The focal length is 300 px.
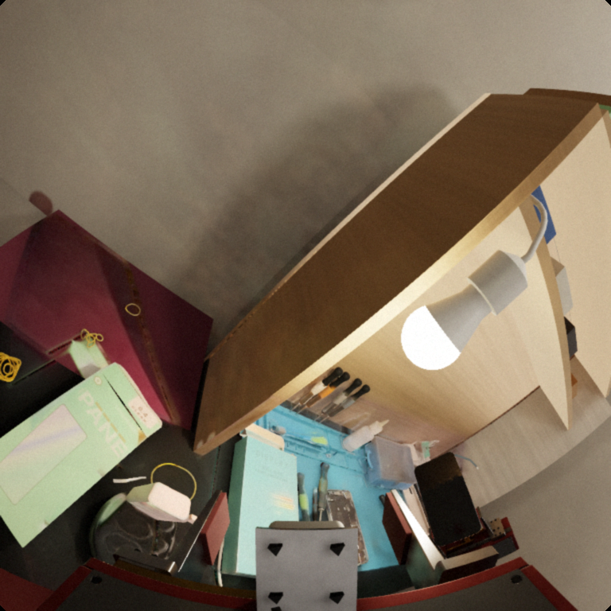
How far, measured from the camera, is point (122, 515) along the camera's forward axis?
194mm

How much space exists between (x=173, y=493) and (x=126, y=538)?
7.8 centimetres

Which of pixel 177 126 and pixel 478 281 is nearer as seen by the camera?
pixel 478 281

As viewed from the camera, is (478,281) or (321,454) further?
(321,454)

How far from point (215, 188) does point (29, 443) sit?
1.480 ft

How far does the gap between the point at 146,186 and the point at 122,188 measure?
0.051 m

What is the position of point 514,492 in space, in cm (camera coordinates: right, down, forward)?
(97.3, 87.3, 93.4)

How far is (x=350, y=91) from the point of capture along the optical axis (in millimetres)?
385

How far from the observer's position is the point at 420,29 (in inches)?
12.46

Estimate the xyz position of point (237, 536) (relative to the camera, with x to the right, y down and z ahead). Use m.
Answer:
(-0.079, 0.268, 0.263)

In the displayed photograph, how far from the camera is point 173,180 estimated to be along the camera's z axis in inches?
17.31

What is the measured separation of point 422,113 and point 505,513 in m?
1.564

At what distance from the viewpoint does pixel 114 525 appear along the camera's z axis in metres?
0.180

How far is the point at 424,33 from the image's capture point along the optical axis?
321 millimetres

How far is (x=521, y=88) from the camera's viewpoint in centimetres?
36.6

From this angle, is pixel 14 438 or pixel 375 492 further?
pixel 375 492

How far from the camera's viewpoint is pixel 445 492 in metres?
0.376
